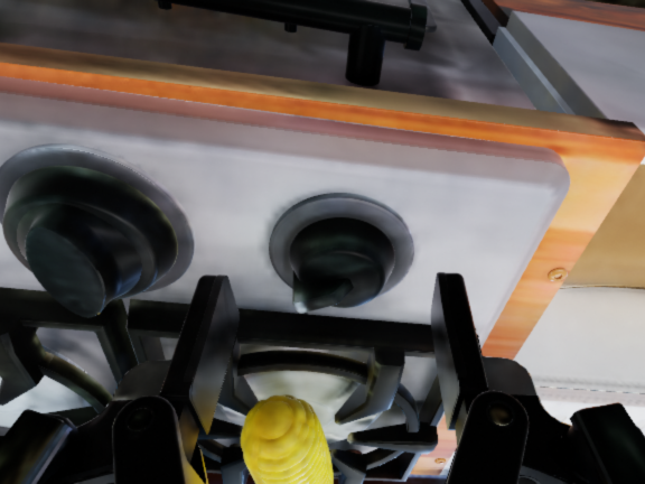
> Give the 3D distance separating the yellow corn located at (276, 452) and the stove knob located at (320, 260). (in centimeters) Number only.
7.2
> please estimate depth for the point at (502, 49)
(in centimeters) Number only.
24.4
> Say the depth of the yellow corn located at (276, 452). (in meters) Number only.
0.153
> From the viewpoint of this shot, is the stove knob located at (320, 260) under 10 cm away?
No.
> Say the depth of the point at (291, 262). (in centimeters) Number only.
14.6
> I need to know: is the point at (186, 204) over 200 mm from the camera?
No.
